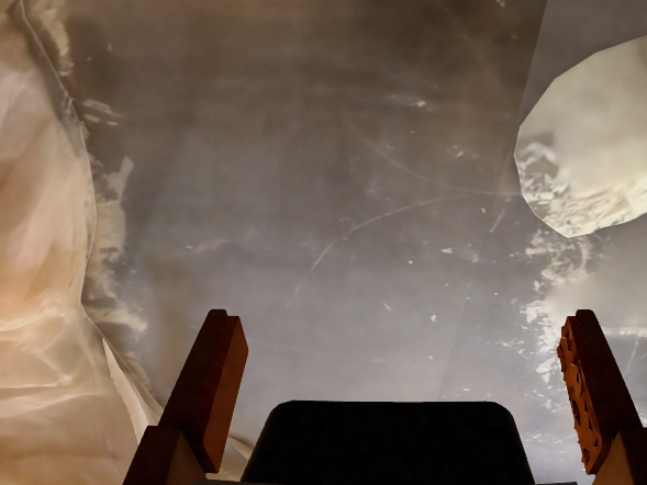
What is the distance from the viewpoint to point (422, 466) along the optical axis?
1.57 inches

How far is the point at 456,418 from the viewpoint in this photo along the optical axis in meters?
0.047

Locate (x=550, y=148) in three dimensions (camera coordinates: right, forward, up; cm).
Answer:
(11.5, 26.9, 5.0)

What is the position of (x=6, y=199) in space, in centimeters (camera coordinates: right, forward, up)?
(-16.8, 26.6, 2.5)

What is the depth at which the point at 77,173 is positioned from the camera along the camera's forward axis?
0.304 meters

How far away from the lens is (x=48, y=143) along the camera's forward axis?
28.2 cm

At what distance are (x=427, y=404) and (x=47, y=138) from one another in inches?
11.44

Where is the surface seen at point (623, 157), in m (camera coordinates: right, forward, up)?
(0.152, 0.258, 0.046)

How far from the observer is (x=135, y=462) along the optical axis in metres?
0.091

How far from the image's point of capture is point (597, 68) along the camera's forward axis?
24.6cm

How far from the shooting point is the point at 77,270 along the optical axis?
337 millimetres

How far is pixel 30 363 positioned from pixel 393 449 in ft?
1.197

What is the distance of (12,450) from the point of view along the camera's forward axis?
0.417 metres

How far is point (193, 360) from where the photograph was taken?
0.115 meters
